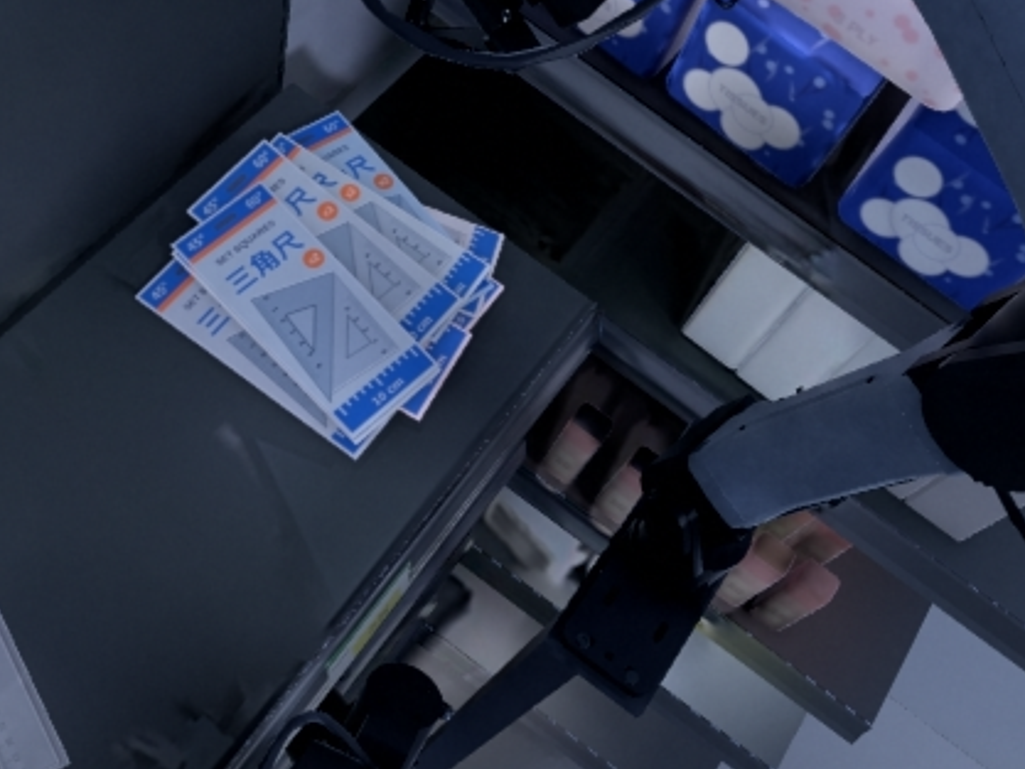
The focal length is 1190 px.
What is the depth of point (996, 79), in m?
0.417
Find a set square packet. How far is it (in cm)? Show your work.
Position in the image: (315, 308)
Edges: (216, 211), (396, 402)
Apparent size = sqrt((396 - 216)**2 + (402 - 211)**2) = 262 px
Real size ~ 19.1 cm
Distance from the camera = focal length * real size / apparent size = 1190 * 19.1 / 262 = 86.8 cm
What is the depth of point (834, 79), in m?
0.869
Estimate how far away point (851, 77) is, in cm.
86.7
